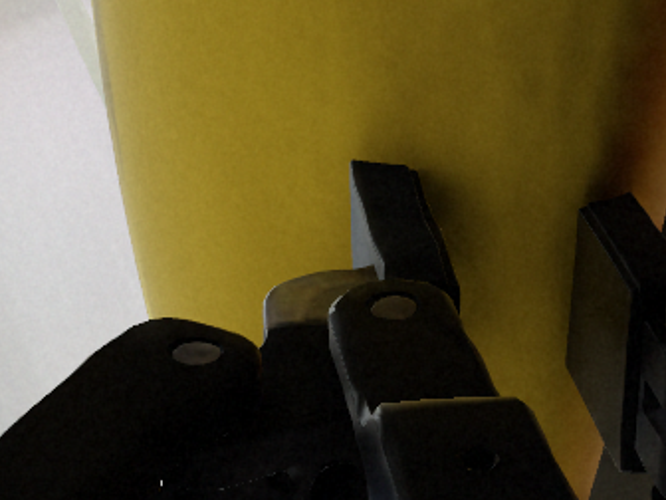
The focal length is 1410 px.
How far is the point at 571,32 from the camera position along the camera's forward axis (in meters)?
0.146

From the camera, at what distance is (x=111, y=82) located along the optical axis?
0.797ft

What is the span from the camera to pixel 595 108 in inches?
5.88

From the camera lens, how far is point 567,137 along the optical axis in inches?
5.97

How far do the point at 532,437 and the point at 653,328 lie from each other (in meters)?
0.039

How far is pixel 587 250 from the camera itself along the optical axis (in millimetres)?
153

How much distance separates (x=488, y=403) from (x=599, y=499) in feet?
1.965

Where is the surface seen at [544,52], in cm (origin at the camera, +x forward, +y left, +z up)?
(14.7, -2.2, 2.1)

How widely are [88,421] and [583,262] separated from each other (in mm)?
64

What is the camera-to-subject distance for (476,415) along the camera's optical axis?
105 millimetres

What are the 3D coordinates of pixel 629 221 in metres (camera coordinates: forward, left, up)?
(0.151, -0.031, 0.003)

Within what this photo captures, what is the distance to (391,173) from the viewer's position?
162 mm

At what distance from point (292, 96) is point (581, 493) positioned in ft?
0.206

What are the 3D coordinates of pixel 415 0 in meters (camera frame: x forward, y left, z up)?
(0.153, -0.009, 0.027)

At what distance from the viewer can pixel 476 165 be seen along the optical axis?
0.514 feet

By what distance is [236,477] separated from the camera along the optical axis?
0.122m
